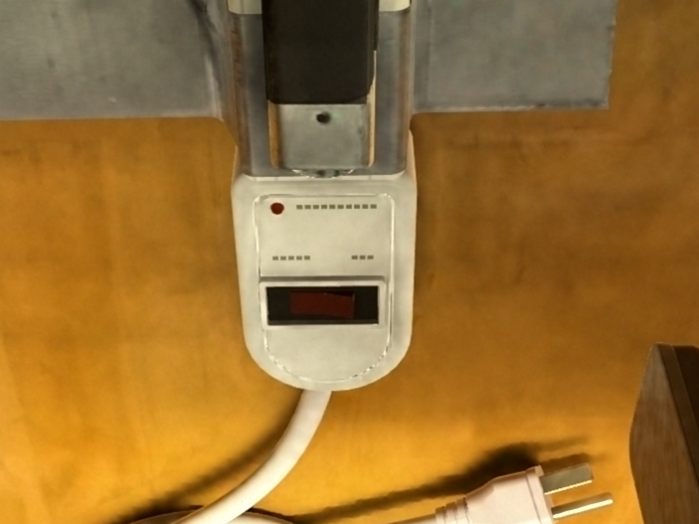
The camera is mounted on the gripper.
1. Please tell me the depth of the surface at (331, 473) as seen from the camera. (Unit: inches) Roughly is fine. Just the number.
16
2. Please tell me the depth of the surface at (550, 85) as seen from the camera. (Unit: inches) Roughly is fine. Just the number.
12
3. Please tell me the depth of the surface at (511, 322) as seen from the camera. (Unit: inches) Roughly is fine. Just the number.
14
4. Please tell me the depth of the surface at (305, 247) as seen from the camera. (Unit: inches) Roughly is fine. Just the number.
12
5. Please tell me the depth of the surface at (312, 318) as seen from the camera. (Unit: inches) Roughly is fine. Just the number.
13
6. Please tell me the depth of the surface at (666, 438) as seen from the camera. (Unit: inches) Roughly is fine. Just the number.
5
